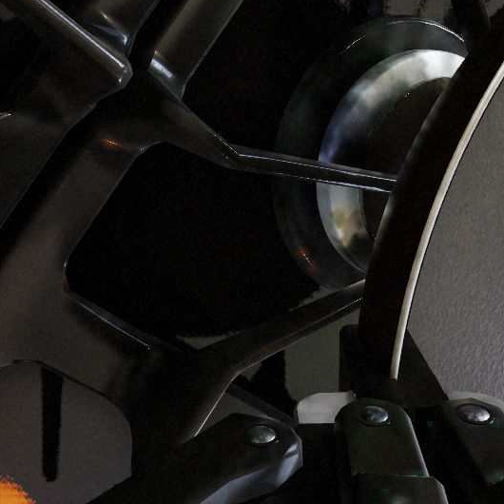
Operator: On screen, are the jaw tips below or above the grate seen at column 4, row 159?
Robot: below
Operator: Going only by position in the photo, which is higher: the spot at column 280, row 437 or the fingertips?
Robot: the fingertips
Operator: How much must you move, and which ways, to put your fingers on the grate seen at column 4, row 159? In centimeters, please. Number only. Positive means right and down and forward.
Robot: (-8.6, -3.8, 4.0)
